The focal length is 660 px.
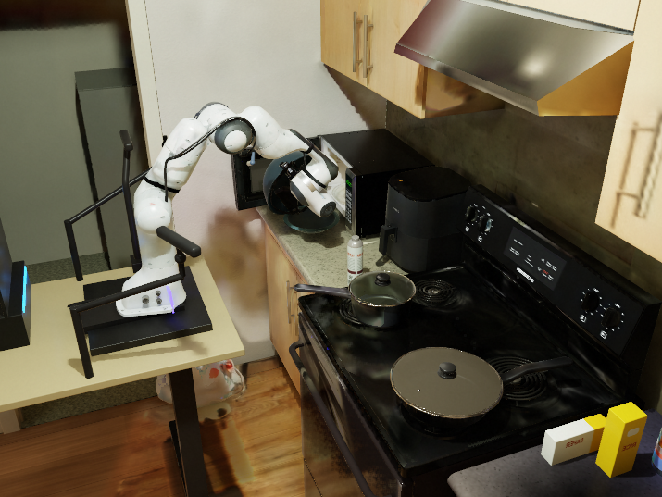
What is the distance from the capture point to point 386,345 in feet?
6.153

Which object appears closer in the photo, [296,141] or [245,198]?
[296,141]

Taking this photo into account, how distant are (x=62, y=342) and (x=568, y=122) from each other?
5.365ft

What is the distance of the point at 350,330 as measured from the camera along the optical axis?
6.365 ft

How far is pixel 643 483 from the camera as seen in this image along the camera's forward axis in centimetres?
149.3

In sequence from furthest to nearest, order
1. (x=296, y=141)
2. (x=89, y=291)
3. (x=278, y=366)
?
(x=278, y=366) > (x=89, y=291) > (x=296, y=141)

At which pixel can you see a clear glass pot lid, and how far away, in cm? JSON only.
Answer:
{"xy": [379, 289], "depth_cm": 190.9}

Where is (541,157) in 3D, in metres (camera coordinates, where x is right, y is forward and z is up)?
(0.624, 1.956, 0.269)

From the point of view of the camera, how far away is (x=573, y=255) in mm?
1737

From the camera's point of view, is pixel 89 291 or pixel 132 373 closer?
pixel 132 373

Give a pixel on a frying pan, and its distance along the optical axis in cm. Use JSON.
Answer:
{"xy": [566, 361], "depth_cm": 166.9}

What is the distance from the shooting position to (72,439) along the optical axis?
9.450 ft

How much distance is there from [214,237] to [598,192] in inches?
65.02

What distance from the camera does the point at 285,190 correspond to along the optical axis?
2358 mm

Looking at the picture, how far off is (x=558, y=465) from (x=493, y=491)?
18.5 cm

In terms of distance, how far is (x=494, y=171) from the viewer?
219.5 cm

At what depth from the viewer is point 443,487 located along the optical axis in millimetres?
1549

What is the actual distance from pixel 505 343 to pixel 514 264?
23.4 cm

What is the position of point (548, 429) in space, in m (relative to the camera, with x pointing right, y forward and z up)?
(0.508, 1.541, -0.424)
